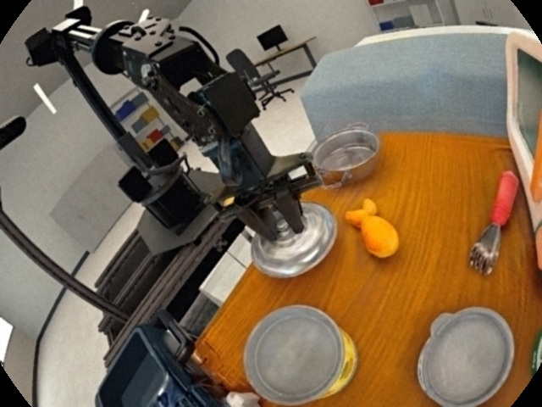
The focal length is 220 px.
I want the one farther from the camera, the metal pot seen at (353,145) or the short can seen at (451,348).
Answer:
metal pot
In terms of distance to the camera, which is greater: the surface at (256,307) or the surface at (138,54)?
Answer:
surface at (256,307)
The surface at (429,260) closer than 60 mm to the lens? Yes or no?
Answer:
No
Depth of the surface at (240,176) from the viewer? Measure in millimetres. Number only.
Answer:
142
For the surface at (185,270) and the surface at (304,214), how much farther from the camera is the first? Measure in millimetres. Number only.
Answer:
90
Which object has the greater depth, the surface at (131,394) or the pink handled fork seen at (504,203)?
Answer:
surface at (131,394)
